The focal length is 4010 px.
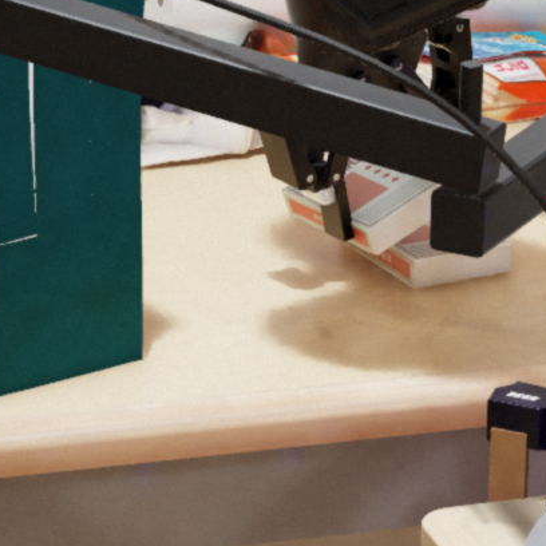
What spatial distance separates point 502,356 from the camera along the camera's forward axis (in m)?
2.23

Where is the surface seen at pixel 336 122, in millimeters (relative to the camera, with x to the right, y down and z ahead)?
(25, -59, 1561)

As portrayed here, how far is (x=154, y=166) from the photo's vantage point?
2.52m

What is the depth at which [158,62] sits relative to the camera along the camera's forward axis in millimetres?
1587

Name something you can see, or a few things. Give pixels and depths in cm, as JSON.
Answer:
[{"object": "blue snack packet", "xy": [498, 42], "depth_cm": 266.1}]

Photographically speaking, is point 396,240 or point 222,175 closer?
point 396,240

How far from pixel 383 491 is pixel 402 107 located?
0.69 m

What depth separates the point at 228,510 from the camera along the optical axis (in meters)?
2.19

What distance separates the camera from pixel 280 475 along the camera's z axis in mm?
2195

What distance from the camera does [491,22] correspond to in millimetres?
2731

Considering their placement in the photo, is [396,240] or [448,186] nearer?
[448,186]

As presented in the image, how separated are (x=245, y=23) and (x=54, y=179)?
568 millimetres

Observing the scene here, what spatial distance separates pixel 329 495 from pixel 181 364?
4.30 inches

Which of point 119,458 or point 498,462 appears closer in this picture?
point 498,462

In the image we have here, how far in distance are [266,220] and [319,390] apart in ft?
0.88

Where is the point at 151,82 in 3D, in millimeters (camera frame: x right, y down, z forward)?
(-48, -76, 1592)

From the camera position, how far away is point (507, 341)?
2249mm

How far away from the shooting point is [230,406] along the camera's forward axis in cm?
216.0
